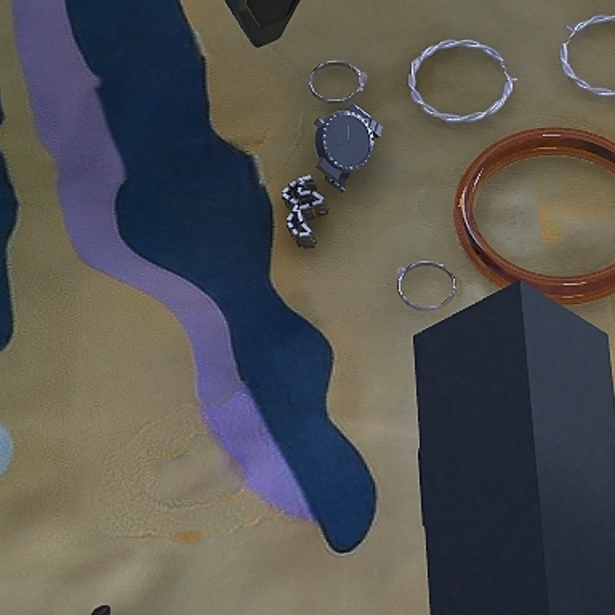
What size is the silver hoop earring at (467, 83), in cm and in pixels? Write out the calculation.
Actual size: about 3.9 cm
Opposite edges: (411, 63), (507, 98)
Size in the image = sqrt((507 - 411)^2 + (98 - 63)^2) = 102 px
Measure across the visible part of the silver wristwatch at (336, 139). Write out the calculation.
Actual size: about 2.4 cm
Opposite edges: (314, 122), (366, 162)
Size in the image = sqrt((366 - 314)^2 + (162 - 122)^2) = 66 px
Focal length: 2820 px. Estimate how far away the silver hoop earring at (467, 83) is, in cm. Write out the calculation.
Distance = focal length * actual size / size in the image = 2820 * 3.9 / 102 = 107.8 cm
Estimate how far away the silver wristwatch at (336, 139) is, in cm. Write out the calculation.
Distance = focal length * actual size / size in the image = 2820 * 2.4 / 66 = 102.5 cm
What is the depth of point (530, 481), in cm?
47.2
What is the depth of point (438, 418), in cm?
49.3
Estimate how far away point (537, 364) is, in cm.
48.6
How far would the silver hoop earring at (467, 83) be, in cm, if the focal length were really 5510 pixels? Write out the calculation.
Distance = focal length * actual size / size in the image = 5510 * 3.9 / 102 = 210.7 cm
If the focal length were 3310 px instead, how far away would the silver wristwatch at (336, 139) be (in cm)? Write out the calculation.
Distance = focal length * actual size / size in the image = 3310 * 2.4 / 66 = 120.4 cm
